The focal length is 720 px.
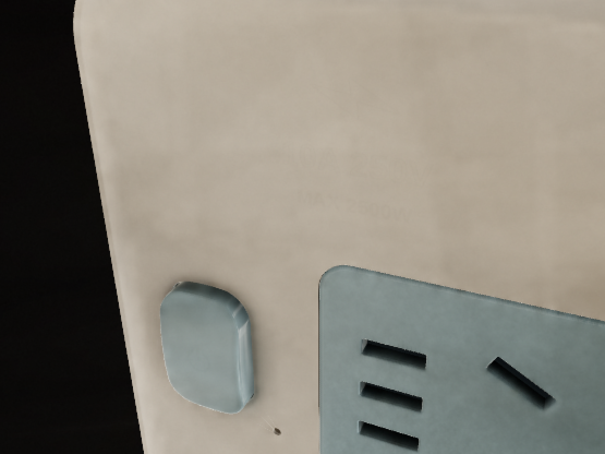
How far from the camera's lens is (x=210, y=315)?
0.087 metres

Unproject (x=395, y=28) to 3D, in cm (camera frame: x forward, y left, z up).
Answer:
(6.4, -0.8, 1.8)

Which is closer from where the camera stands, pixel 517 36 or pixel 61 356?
pixel 517 36

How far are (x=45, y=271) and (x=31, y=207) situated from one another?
0.133 metres

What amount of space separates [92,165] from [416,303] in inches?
55.75

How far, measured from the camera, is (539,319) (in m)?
0.072

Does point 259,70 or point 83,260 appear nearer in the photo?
point 259,70

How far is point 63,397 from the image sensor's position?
4.735ft

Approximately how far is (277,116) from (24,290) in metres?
1.486

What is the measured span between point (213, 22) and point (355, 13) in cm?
1.5

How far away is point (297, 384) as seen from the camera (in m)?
0.090

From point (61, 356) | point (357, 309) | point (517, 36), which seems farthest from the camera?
point (61, 356)

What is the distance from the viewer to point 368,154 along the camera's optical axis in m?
0.071

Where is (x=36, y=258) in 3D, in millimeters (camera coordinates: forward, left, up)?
(1457, 542, -63)

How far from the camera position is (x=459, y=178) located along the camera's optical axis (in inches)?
2.69

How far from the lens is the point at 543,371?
74 mm

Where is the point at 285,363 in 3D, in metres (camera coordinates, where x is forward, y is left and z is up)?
(0.089, 0.002, -0.017)

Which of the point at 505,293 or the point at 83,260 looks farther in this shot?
the point at 83,260

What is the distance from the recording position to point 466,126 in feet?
0.216

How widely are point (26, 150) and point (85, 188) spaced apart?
0.133m

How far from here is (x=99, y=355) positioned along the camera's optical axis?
1463 mm

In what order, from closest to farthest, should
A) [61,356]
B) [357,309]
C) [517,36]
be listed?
[517,36]
[357,309]
[61,356]
